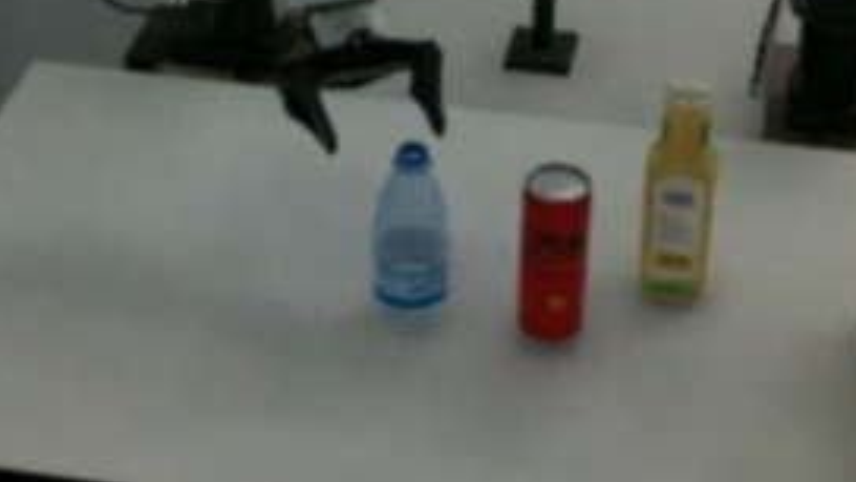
**Question:** please estimate depth for the clear water bottle @ (407, 304)
Roughly is fine.
**Answer:** 1.9 meters

**Question:** Does the clear water bottle @ (407, 304) surpass 0.11 meters in width? Answer yes or no.
**Answer:** no

